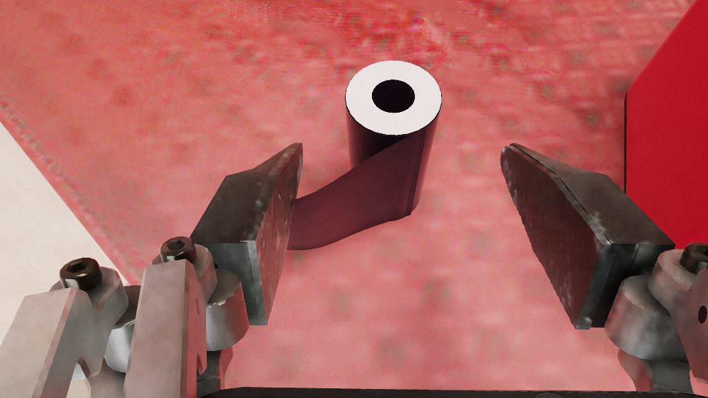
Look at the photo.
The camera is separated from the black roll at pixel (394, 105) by 147 mm.
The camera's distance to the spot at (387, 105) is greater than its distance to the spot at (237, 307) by 73 mm.
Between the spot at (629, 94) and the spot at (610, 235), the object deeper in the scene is the spot at (629, 94).
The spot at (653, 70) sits 181 mm from the camera.
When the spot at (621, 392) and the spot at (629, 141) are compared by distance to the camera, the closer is the spot at (621, 392).
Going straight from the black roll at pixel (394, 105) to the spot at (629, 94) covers 122 mm.
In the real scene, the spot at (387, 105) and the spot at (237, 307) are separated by 93 mm, point to point.
